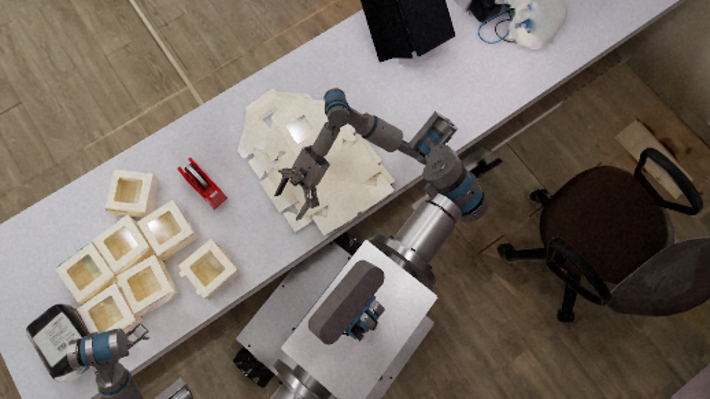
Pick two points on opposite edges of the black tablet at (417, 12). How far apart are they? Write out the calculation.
Actual size: about 27.9 cm
Endpoints: (368, 28), (446, 4)
Size in pixels = sqrt((446 - 368)^2 + (28 - 4)^2) = 82 px
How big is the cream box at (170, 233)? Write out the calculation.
Actual size: about 15.2 cm
Endpoints: (155, 209), (180, 250)
Size in pixels = sqrt((180 - 155)^2 + (250 - 209)^2) = 48 px
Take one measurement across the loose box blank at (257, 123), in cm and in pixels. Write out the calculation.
Actual size: about 22.5 cm
Endpoints: (242, 148), (276, 96)
Size in pixels = sqrt((276 - 242)^2 + (148 - 96)^2) = 62 px
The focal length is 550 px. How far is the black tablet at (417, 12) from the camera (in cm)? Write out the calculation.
Distance from the camera = focal length * actual size / size in pixels = 550 * 27.9 / 82 = 187.1 cm
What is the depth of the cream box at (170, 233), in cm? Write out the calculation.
Distance from the camera = focal length * actual size / size in pixels = 550 * 15.2 / 48 = 174.2 cm
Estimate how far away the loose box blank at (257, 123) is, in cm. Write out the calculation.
Distance from the camera = focal length * actual size / size in pixels = 550 * 22.5 / 62 = 199.6 cm
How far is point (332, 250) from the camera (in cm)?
230.2
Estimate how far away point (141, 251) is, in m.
1.69
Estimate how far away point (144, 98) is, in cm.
289.2
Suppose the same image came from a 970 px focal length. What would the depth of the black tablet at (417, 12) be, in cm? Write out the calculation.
Distance from the camera = focal length * actual size / size in pixels = 970 * 27.9 / 82 = 330.0 cm
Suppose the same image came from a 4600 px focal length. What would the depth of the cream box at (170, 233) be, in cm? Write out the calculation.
Distance from the camera = focal length * actual size / size in pixels = 4600 * 15.2 / 48 = 1456.7 cm
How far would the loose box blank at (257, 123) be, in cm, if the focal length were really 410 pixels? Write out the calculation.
Distance from the camera = focal length * actual size / size in pixels = 410 * 22.5 / 62 = 148.8 cm
